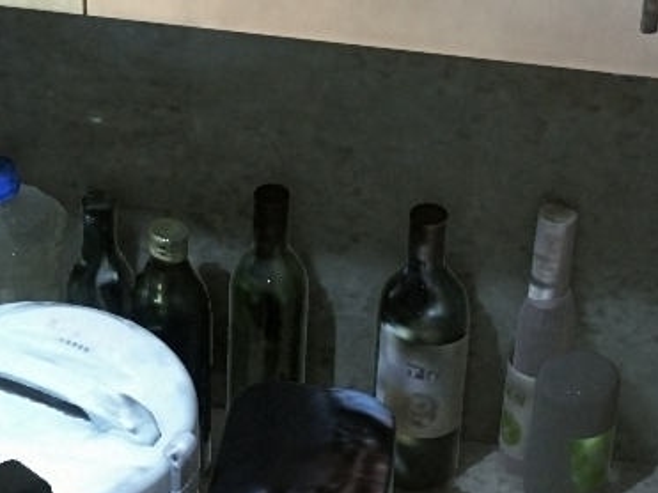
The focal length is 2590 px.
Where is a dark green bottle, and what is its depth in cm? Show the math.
Position in the image: (426, 398)
Edge pixels: (374, 344), (468, 349)
Apparent size = sqrt((468 - 374)^2 + (349 - 344)^2) = 94 px
Actual size ≈ 8.0 cm
Depth = focal length * actual size / apparent size = 2590 * 8.0 / 94 = 220.4 cm
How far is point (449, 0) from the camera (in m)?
1.736
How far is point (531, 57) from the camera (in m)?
1.750
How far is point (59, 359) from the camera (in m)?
2.072
